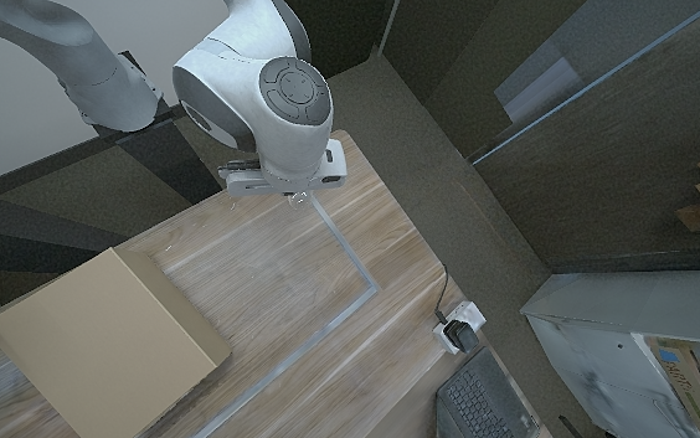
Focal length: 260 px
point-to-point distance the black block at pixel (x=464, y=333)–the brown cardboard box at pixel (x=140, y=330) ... 0.71 metres
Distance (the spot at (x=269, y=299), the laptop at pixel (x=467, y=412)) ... 0.67 metres
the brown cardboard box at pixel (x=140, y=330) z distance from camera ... 0.49 metres
